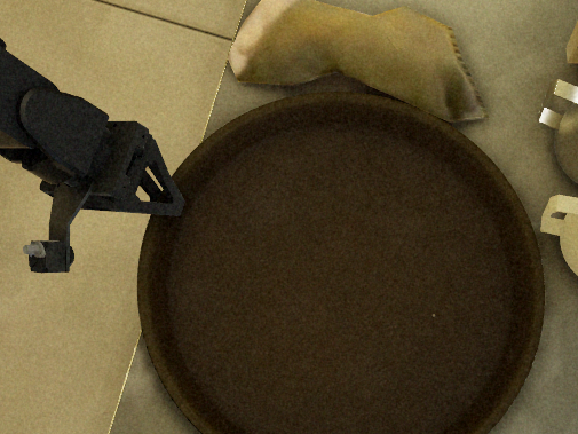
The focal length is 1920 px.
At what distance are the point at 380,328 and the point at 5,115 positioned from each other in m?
0.38

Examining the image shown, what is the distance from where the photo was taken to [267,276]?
5.416 feet

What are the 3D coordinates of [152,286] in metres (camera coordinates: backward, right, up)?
(-1.625, -0.115, -0.059)

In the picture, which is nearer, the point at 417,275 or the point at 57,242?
the point at 57,242

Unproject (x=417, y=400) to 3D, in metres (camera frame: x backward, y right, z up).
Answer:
(-1.631, 0.109, -0.155)

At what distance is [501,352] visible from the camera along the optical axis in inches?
64.82

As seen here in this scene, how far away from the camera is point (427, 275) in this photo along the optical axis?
166.1cm

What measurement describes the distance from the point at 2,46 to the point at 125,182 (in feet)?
0.48

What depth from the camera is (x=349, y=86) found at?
67.19 inches

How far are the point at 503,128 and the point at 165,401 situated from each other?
38.5cm

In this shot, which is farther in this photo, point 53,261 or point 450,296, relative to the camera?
point 450,296

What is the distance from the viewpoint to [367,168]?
66.25 inches

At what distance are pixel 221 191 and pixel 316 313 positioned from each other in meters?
0.14

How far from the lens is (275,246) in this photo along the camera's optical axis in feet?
5.44

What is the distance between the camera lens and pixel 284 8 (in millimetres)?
1693

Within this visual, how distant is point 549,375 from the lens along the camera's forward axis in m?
1.65

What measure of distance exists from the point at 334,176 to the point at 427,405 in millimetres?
215

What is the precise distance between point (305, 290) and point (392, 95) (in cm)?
18.9

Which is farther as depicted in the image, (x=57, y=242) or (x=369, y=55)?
(x=369, y=55)

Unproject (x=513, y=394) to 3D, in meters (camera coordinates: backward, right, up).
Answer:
(-1.616, 0.188, -0.149)

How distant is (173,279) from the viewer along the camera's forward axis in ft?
5.39
